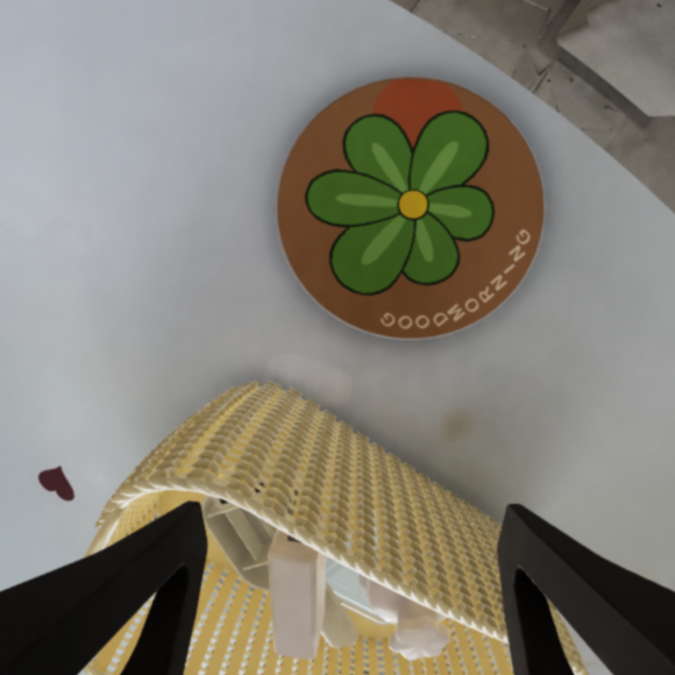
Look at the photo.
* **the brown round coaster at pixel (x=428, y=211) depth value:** 18 centimetres
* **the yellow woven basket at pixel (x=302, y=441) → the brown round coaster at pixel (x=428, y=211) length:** 9 centimetres
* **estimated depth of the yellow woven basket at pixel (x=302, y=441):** 17 centimetres
